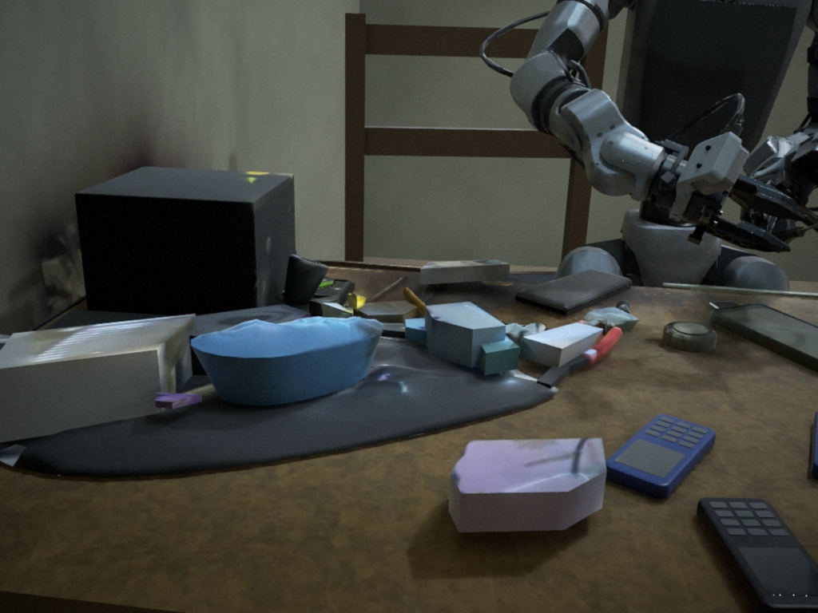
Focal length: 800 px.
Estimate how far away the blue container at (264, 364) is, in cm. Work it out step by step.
True size ≈ 14.9 cm
Edges: (202, 364), (373, 357)
Size in pixels = √((373 − 202)² + (364 − 357)²) = 171 px
Depth = focal length × true size ÷ size in pixels = 800 × 14.9 ÷ 171 = 69.7 cm
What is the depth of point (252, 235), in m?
0.834
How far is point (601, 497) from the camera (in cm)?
52.4
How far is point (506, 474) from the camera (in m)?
0.510
